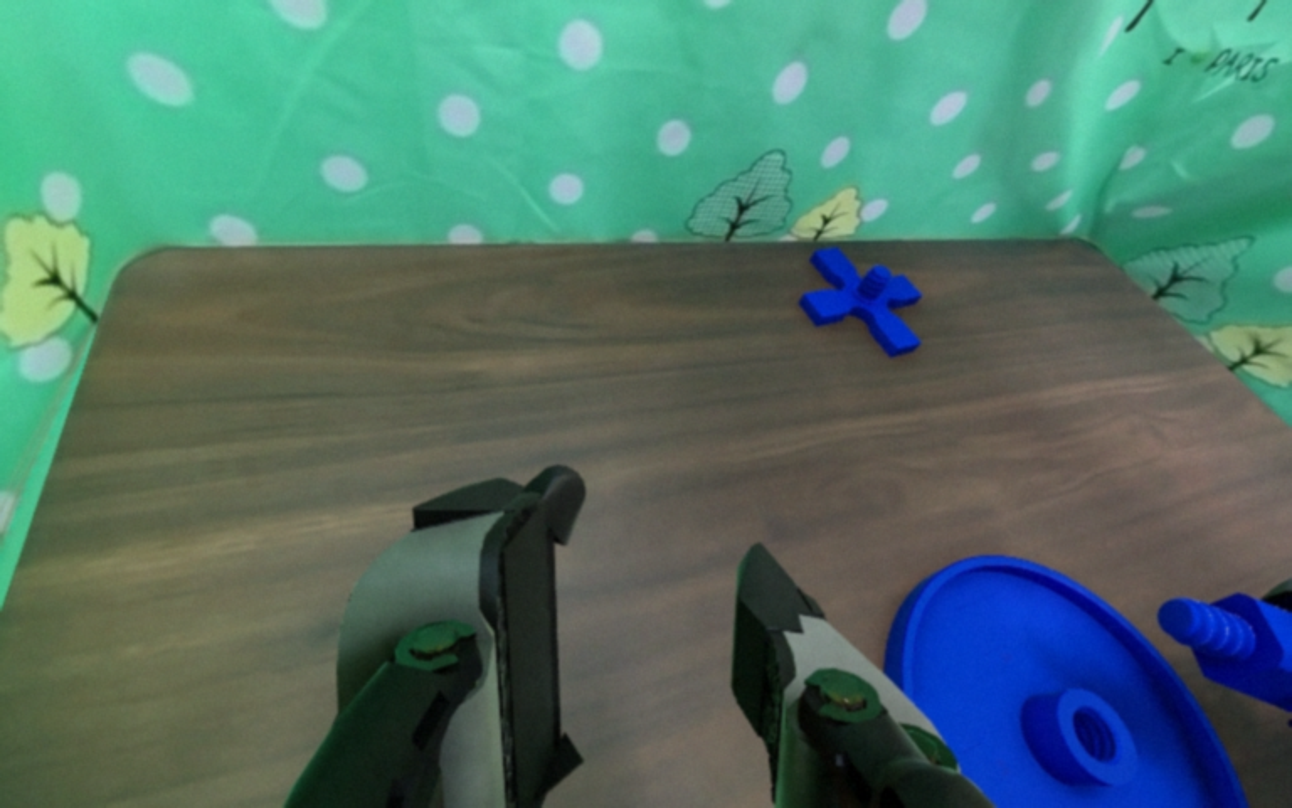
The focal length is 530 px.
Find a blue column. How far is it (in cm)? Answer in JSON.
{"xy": [1252, 640], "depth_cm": 23.5}
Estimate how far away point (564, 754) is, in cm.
9.9
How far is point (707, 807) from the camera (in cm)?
24.8
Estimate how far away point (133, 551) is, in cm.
25.7
